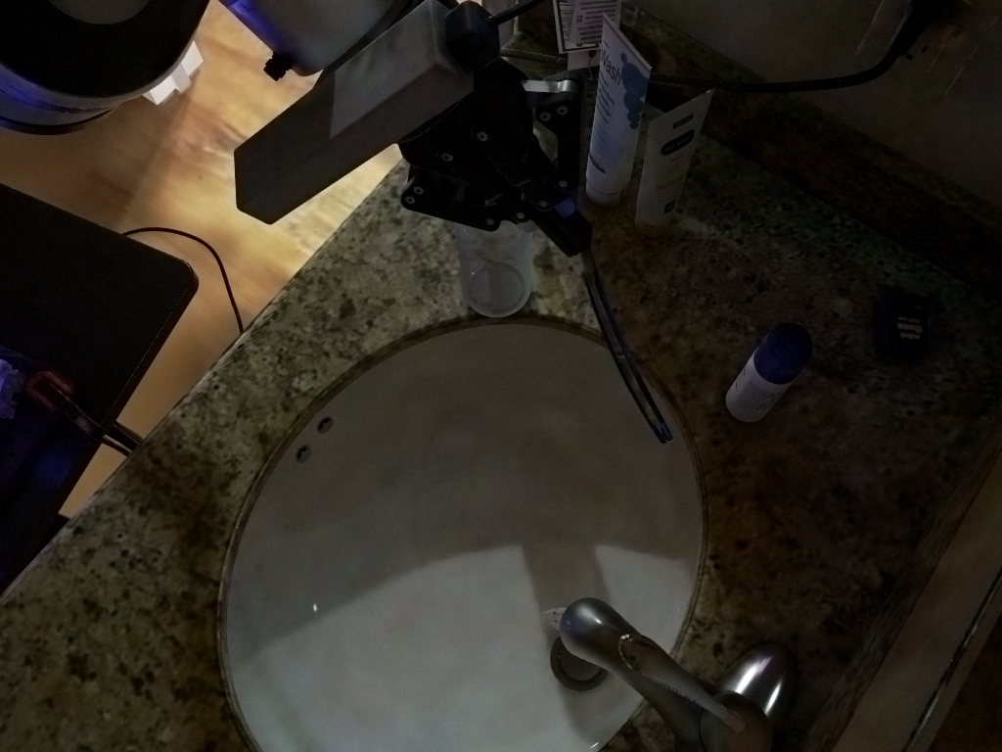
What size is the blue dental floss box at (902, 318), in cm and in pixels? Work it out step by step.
True span ≈ 5.2 cm
Edge pixels: (902, 293), (902, 353)
Apparent span = 353 − 293 = 60 px
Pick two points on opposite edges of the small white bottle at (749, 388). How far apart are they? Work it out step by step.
True span ≈ 3.4 cm
Edge pixels: (736, 379), (773, 404)
Apparent span = √((773 − 736)² + (404 − 379)²) = 45 px
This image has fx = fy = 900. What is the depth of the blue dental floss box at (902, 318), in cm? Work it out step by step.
Distance from the camera = focal length × true span / apparent span = 900 × 5.2 / 60 = 78.0 cm
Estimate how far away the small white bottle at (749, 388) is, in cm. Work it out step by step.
Distance from the camera = focal length × true span / apparent span = 900 × 3.4 / 45 = 68.0 cm
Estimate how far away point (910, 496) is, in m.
0.709
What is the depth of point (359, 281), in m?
0.786
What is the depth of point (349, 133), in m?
0.371
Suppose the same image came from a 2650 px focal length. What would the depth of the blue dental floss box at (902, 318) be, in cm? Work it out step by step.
Distance from the camera = focal length × true span / apparent span = 2650 × 5.2 / 60 = 229.7 cm
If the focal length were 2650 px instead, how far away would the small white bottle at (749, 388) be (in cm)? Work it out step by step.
Distance from the camera = focal length × true span / apparent span = 2650 × 3.4 / 45 = 200.2 cm
